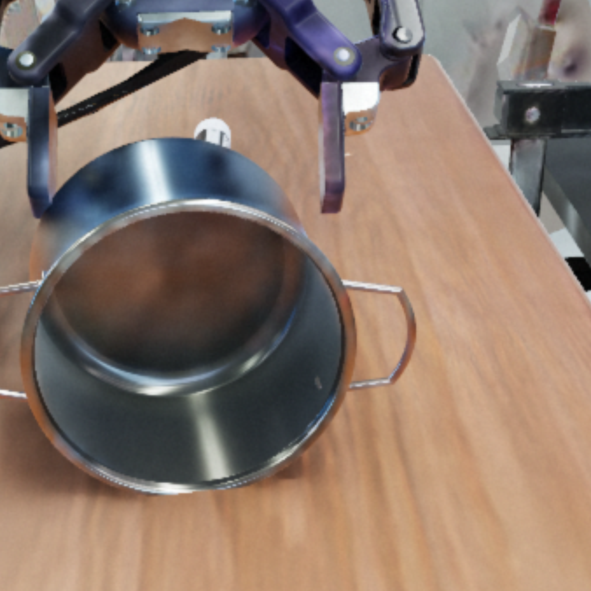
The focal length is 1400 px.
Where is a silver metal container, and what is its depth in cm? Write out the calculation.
Location: (194, 289)
Edge pixels: (41, 216), (310, 447)
Apparent size = sqrt((310 - 41)**2 + (447 - 216)**2) = 355 px
Real size ~ 10.8 cm
Depth = focal length * real size / apparent size = 1400 * 10.8 / 355 = 42.6 cm
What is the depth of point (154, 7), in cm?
45.2
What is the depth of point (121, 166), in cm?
42.3
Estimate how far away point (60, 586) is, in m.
0.384
